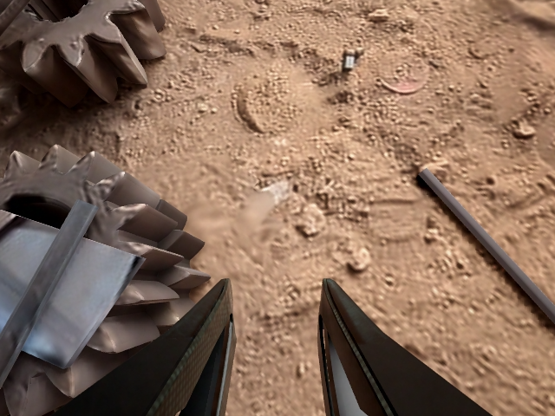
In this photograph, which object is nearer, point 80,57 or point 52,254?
point 52,254

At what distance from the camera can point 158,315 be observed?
20.0 cm

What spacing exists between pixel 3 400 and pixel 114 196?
13.0 cm

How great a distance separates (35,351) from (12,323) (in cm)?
2.0

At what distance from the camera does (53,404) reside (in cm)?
15.8

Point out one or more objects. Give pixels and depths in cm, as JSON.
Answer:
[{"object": "grey metal rod", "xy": [506, 264], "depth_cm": 24.5}]

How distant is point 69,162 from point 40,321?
10.8 centimetres

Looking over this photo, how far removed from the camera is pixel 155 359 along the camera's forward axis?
53mm

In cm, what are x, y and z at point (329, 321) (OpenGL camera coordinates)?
(1.5, -3.2, -7.6)

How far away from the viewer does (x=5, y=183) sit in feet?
0.593

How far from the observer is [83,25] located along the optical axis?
27.7 centimetres

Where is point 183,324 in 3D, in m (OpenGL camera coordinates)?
(-0.023, -0.029, -0.066)

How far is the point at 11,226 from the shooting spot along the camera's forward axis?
0.166m

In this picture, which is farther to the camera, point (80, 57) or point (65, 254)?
point (80, 57)

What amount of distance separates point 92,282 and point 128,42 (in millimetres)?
296

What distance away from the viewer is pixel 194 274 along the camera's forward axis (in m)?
0.218

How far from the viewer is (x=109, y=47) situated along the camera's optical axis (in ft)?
0.913

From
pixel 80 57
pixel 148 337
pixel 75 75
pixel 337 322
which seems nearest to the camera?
pixel 337 322
